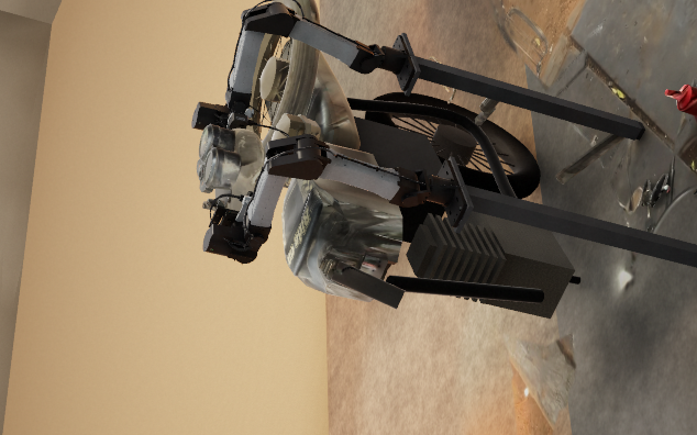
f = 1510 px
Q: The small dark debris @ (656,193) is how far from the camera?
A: 4.19 m.
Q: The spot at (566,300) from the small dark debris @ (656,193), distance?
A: 0.53 m.
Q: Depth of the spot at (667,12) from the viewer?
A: 4.40 m.
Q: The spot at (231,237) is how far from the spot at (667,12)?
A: 1.57 m.
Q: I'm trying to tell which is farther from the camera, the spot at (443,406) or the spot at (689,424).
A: The spot at (443,406).
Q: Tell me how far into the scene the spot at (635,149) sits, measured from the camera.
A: 4.39 m.
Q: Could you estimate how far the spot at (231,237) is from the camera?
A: 3.63 m.
